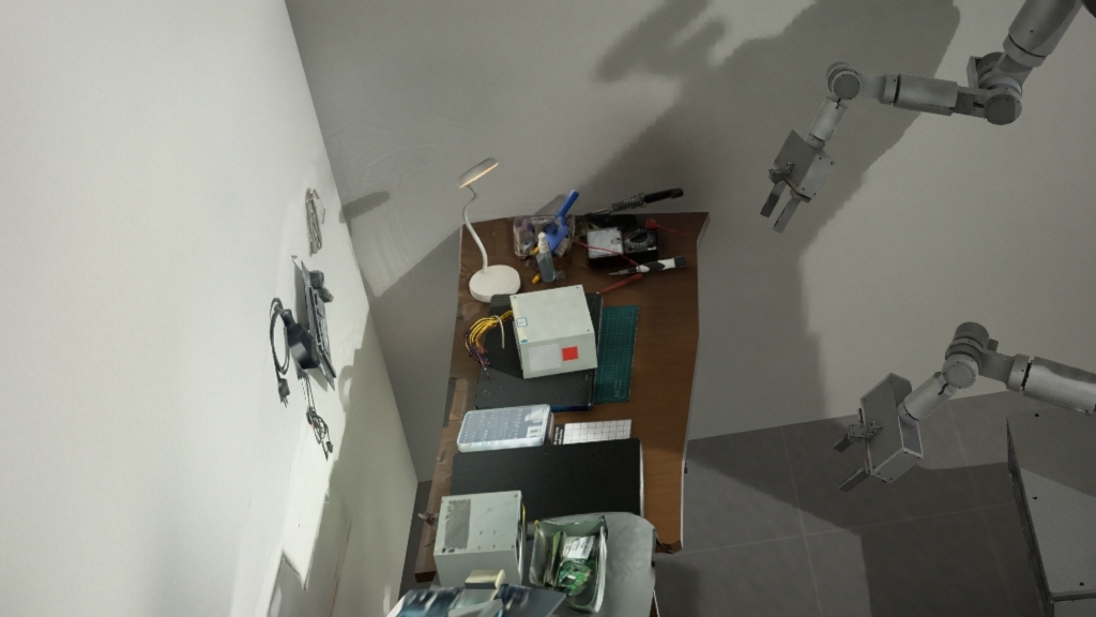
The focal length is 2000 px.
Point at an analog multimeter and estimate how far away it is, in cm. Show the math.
Position in the image: (622, 242)
Endpoints: (587, 249), (658, 242)
Apparent size = sqrt((658 - 587)**2 + (249 - 242)**2) = 71 px
True size ~ 15.0 cm
Distance from the camera = focal length * true size / apparent size = 2000 * 15.0 / 71 = 422.5 cm
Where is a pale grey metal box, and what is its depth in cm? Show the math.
Position in the image: (544, 337)
Endpoints: (518, 337), (591, 325)
Apparent size = sqrt((591 - 518)**2 + (337 - 325)**2) = 74 px
True size ~ 14.6 cm
Distance from the camera = focal length * true size / apparent size = 2000 * 14.6 / 74 = 394.6 cm
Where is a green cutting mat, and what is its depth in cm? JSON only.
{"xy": [623, 330], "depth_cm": 403.7}
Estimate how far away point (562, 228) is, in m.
4.26
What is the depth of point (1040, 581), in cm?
393.0
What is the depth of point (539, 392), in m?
3.89
